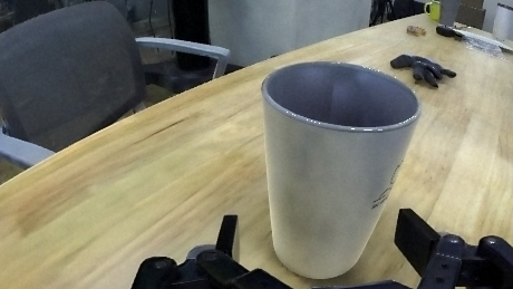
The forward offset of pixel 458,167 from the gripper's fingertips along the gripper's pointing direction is 5.2 in.
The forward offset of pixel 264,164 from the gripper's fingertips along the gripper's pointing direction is 5.7 in.
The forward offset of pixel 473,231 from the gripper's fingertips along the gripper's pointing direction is 1.9 in.
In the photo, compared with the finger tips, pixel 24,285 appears lower.
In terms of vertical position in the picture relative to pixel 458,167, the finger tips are further down.
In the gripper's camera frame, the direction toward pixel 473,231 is down.
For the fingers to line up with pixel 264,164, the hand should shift 1.1 in left.
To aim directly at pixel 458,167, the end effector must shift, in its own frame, down.
